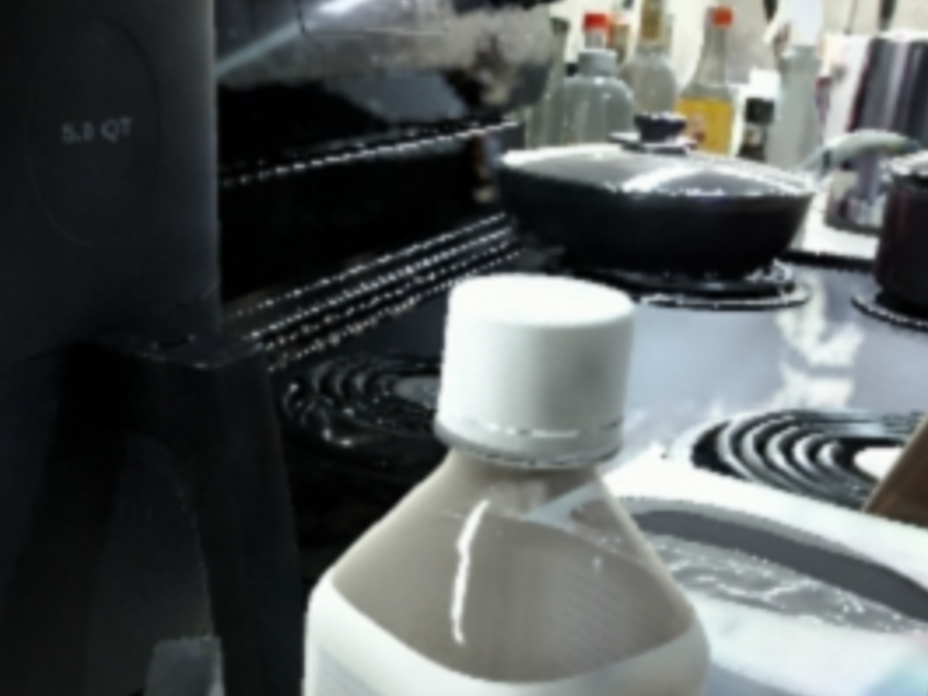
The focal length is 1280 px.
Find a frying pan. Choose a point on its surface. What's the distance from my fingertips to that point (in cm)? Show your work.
Where the fingertips would meet: pixel (557, 657), depth ≈ 16.9 cm
Frying pan: pixel (555, 215), depth ≈ 98.6 cm
Ahead = object depth - fingertip depth = 98.6 - 16.9 = 81.7 cm
Right of the fingertips ≈ 11.5 cm
Down from the fingertips ≈ -21.2 cm
Total distance = sqrt(ahead^2 + right^2 + down^2) = sqrt(81.7^2 + 11.5^2 + (-21.2)^2) = 85.2 cm
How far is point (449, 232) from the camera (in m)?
1.053
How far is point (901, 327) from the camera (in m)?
0.930
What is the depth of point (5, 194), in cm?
34.7
